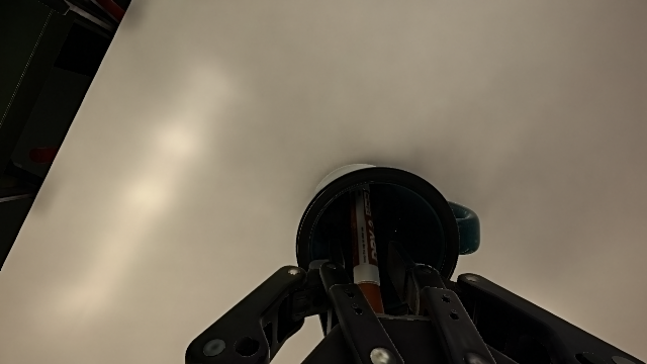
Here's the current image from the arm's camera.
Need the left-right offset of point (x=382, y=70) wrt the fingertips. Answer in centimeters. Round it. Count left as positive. -3
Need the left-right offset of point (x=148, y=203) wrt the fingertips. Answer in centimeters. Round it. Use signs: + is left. +20
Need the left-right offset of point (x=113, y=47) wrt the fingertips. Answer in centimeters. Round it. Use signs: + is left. +22
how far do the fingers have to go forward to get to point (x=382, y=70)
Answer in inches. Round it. 3
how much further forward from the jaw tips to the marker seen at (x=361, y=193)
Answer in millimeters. 36
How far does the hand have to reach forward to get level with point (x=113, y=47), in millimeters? 78
